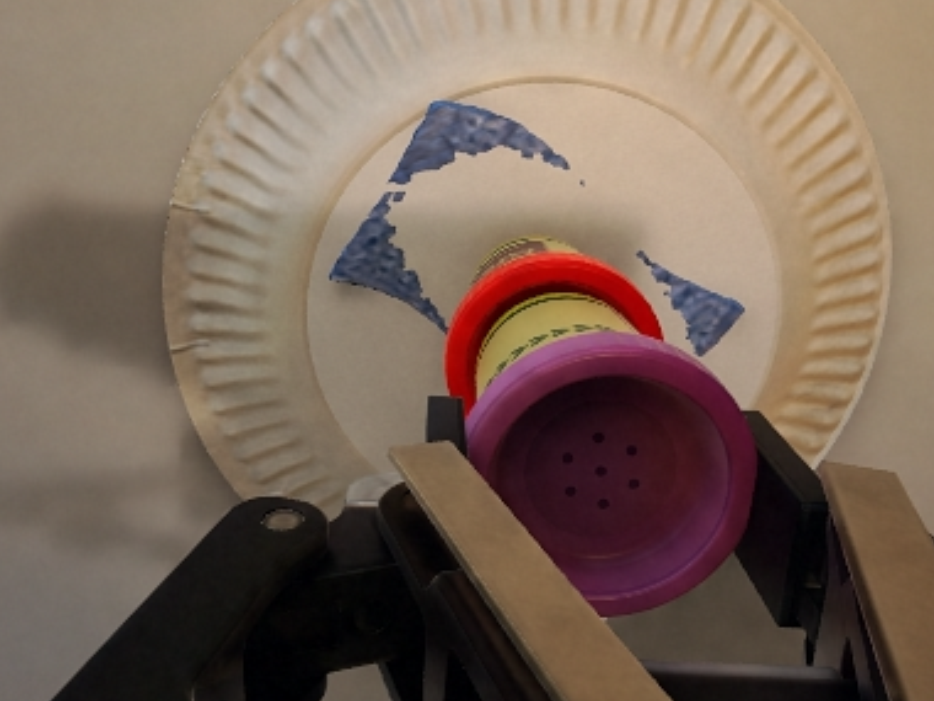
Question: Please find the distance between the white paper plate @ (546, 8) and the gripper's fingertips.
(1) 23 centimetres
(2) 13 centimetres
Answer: 2

